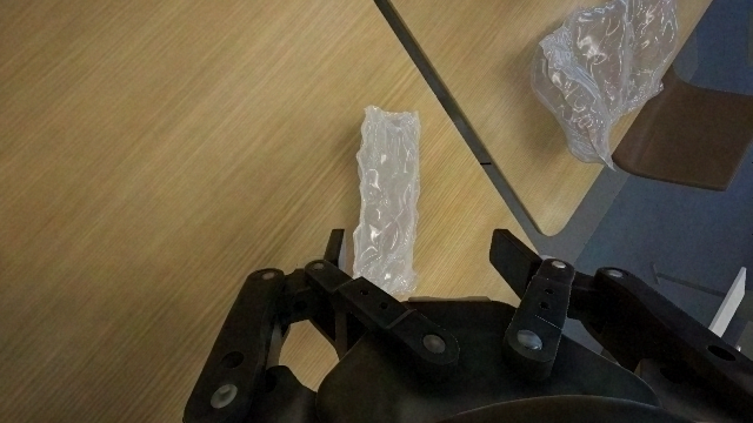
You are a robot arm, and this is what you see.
Tell me the end-effector-frame translation to pixel [419, 27]. [cm] Count right and up and forward as positive.
(2, 14, 15)
Distance and direction, both horizontal and vertical, from the gripper's aim to pixel [41, 19] (cm)? Positive means right and up.
(-21, 12)
Based on the hand-eye camera, up or down to aim at pixel [401, 106]?
up
How far does the hand need to go straight ahead to be even with pixel [401, 106] (cm)?
13
